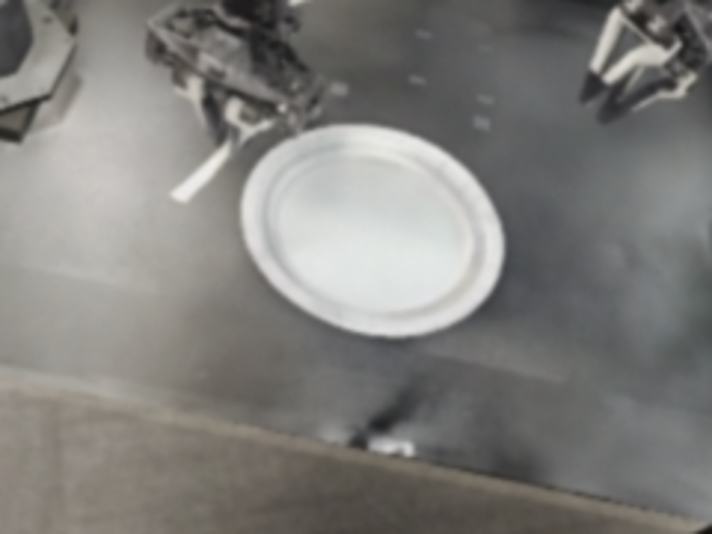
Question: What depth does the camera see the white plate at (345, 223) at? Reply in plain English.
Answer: Depth: 78cm.

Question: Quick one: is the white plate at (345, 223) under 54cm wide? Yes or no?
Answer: yes

